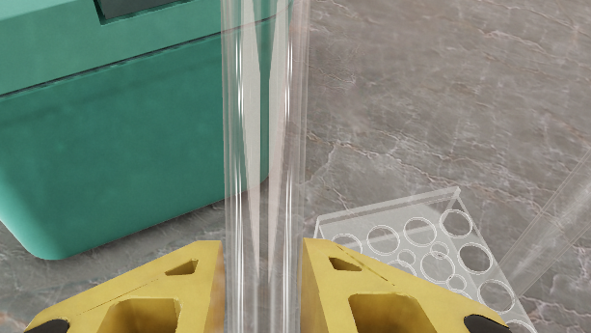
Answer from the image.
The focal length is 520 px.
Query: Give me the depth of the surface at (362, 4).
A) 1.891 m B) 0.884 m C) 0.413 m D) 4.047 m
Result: C
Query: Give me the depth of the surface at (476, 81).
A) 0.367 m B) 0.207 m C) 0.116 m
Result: A
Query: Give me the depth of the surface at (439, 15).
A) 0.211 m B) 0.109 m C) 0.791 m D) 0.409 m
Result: D
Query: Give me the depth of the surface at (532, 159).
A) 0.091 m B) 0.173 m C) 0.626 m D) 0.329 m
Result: D
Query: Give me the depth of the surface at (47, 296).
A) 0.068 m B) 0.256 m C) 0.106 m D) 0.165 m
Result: B
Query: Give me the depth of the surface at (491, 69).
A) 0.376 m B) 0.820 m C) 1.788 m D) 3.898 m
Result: A
